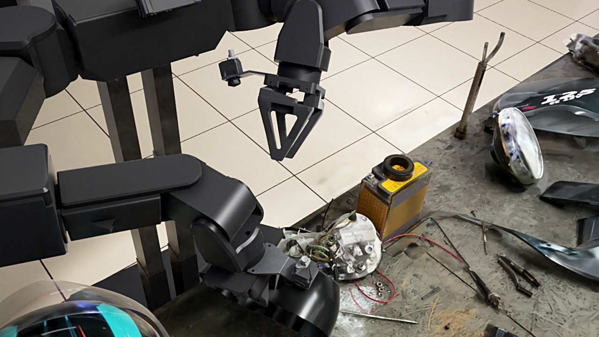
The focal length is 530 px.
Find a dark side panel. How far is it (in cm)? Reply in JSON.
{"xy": [578, 261], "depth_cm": 92.0}
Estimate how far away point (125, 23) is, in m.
0.822
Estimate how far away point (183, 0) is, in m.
0.786
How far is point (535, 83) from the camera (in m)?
1.317
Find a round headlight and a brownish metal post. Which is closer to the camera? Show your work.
Round headlight: at (512, 128), depth ≈ 106.1 cm
Brownish metal post: at (460, 133), depth ≈ 121.2 cm
Compare the depths: 106.1 < 121.2
Answer: round headlight
